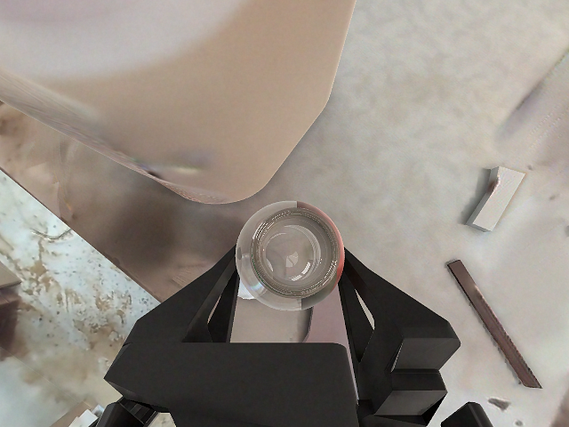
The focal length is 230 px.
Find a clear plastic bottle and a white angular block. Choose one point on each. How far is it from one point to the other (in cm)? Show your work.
Clear plastic bottle: at (276, 252), depth: about 25.1 cm
White angular block: at (492, 197), depth: about 30.3 cm
Difference across the image: about 28.9 cm
Depth difference = 30.3 - 25.1 = 5.2 cm
Total distance = sqrt(difference across the image^2 + depth difference^2) = sqrt(28.9^2 + 5.2^2) = 29.4 cm
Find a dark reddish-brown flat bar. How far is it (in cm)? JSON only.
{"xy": [471, 295], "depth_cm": 29.1}
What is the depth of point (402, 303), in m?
0.087
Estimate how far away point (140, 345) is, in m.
0.070
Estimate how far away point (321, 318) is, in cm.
28.0
